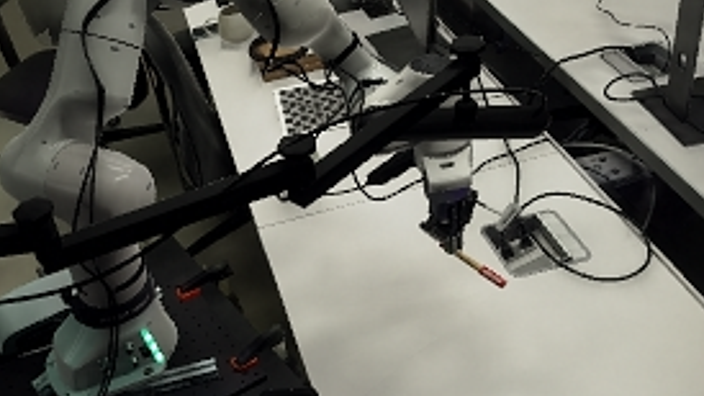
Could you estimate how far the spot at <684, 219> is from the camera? That's 1.98 meters.
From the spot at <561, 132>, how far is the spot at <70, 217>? Around 2.48 meters, point to point.
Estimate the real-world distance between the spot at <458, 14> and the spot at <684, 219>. It comes to 1.09 meters.
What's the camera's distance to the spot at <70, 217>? Around 1.01 meters.
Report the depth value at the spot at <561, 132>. 3.21 meters, roughly.
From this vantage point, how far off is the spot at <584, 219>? About 1.68 meters from the camera.
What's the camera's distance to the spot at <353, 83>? It's about 1.33 meters away.
